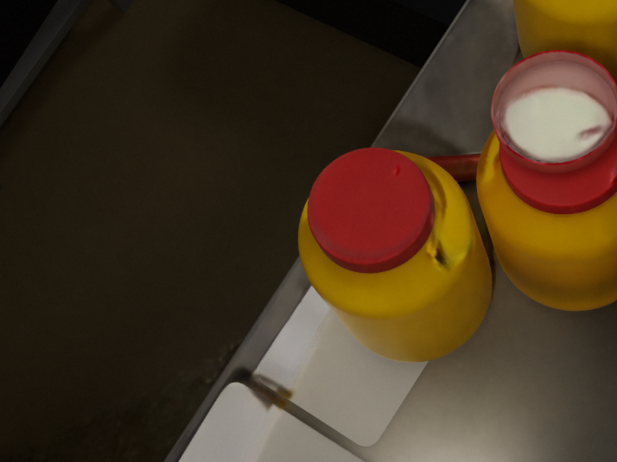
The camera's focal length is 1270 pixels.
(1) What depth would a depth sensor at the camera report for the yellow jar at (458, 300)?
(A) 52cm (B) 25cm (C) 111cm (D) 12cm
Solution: (C) 111cm
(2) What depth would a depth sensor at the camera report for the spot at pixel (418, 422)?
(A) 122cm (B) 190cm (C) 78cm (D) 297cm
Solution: (A) 122cm
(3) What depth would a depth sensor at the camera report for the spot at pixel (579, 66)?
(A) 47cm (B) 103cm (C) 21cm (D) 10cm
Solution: (B) 103cm
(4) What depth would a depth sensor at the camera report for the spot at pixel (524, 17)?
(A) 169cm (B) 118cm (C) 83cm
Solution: (B) 118cm
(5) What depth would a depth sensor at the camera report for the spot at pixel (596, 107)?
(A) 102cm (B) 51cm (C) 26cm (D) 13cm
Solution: (A) 102cm
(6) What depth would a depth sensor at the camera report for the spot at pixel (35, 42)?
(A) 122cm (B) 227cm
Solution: (B) 227cm
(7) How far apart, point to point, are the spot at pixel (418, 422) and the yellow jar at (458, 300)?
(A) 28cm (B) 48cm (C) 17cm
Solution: (C) 17cm
